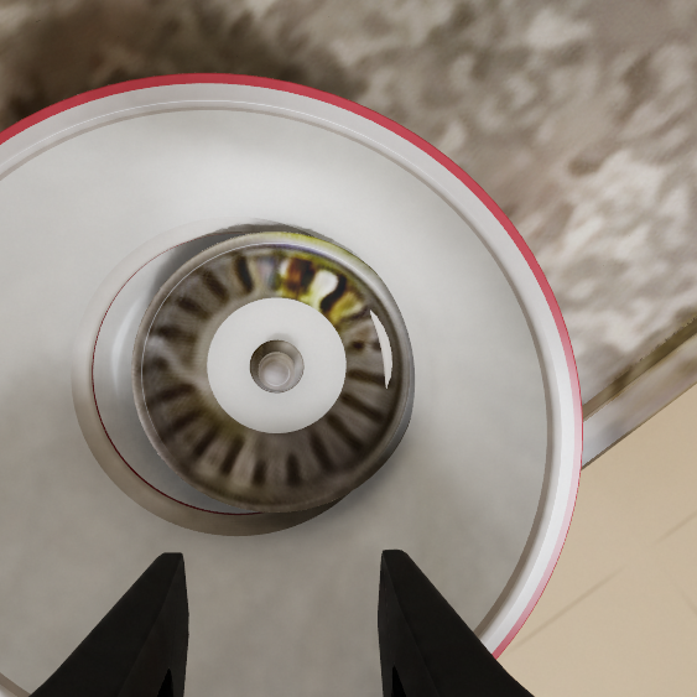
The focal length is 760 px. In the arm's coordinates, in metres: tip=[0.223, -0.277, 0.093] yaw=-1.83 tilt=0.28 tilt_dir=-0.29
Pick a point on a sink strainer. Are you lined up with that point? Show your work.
Sink strainer: at (171, 322)
Spot straight below the gripper: (283, 380)
Offset right in the image ≈ -0.033 m
Offset up in the image ≈ 0.018 m
Image right, in the arm's axes = (cos(yaw), sin(yaw)) = (cos(-1.83), sin(-1.83)) = (-0.256, -0.967)
Image up, in the arm's axes = (-sin(yaw), cos(yaw)) = (0.967, -0.256)
Move = offset right × image right + offset up × image up = -0.033 × (-0.256, -0.967) + 0.018 × (0.967, -0.256) = (0.026, 0.027) m
Goal = tip + move = (0.223, -0.277) + (0.026, 0.027) = (0.249, -0.250) m
Length of the move = √(0.026² + 0.027²) = 0.037 m
Lined up (within 0.02 m)? 0.037 ≥ 0.02, so no
